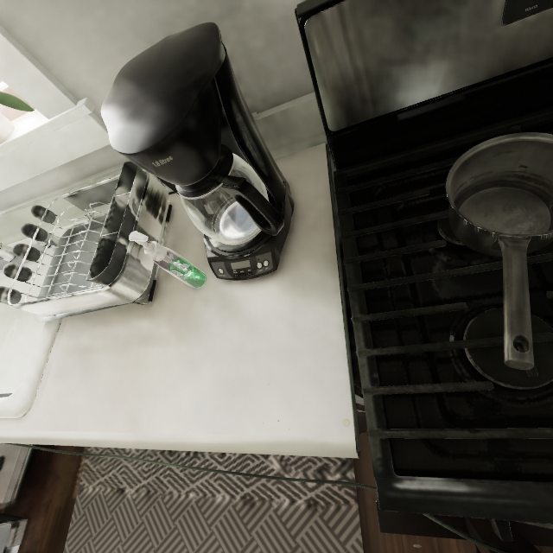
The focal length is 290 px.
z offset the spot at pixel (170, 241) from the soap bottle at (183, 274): 16.0cm
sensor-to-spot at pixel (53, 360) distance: 70.0cm
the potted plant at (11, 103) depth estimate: 64.7cm
